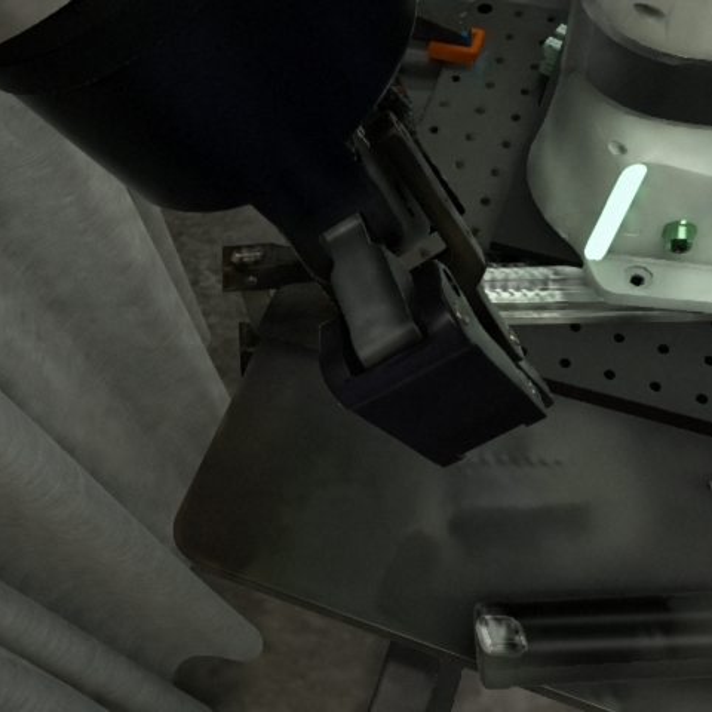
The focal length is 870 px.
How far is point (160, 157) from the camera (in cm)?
15.0
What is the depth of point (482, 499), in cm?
48.3
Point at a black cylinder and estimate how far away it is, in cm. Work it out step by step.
Pixel: (592, 645)
Endpoints: (637, 594), (641, 680)
Size in the image = sqrt((641 - 637)^2 + (680 - 594)^2) = 86 px
True size ≈ 3.9 cm
Distance from the camera = focal length * true size / size in the image = 870 * 3.9 / 86 = 39.5 cm
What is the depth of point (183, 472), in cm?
115.4
